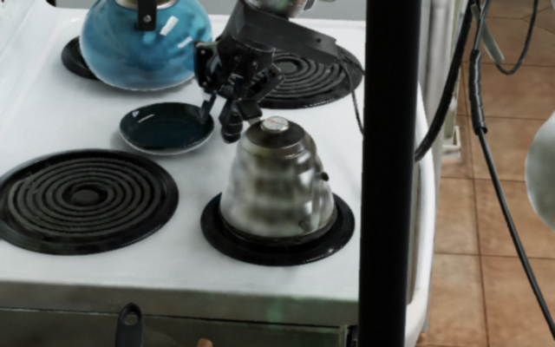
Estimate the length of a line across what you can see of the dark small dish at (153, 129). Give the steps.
Real size ≈ 13.0 cm
Edges: (119, 128), (214, 128)
Size in pixels = 214 − 119 = 95 px
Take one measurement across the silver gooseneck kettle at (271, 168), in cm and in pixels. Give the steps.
Real size ≈ 11.4 cm
Edges: (230, 168), (324, 170)
Size in pixels = √((324 − 230)² + (170 − 168)²) = 94 px
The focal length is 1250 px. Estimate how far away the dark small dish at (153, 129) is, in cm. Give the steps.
Distance = focal length × real size / size in pixels = 1250 × 13.0 / 95 = 171.1 cm
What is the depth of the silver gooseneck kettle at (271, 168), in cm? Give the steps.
Distance = focal length × real size / size in pixels = 1250 × 11.4 / 94 = 151.6 cm
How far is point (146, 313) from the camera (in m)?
1.450
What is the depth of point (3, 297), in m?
1.455
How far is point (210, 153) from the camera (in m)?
1.699
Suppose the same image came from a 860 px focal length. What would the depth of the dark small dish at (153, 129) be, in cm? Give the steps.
Distance = focal length × real size / size in pixels = 860 × 13.0 / 95 = 117.7 cm
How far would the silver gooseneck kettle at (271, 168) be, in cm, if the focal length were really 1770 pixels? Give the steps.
Distance = focal length × real size / size in pixels = 1770 × 11.4 / 94 = 214.7 cm
